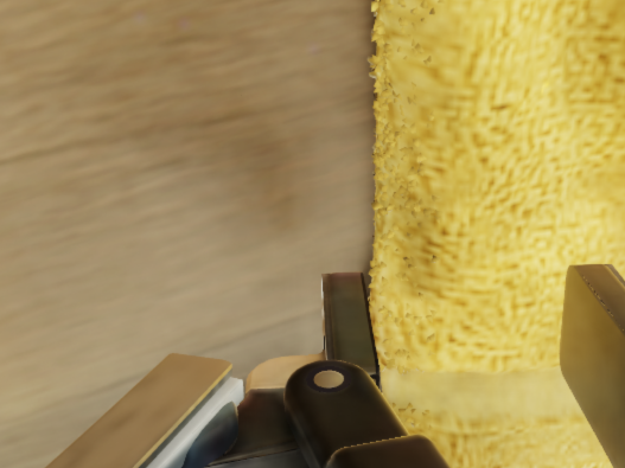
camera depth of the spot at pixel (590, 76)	16.5 centimeters
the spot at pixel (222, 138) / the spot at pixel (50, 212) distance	3.5 centimeters
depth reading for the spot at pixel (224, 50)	16.4 centimeters
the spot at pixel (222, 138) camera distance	17.0 centimeters
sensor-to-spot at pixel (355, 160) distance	17.9 centimeters
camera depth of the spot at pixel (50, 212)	16.8 centimeters
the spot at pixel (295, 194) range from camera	17.9 centimeters
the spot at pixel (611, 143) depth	17.2 centimeters
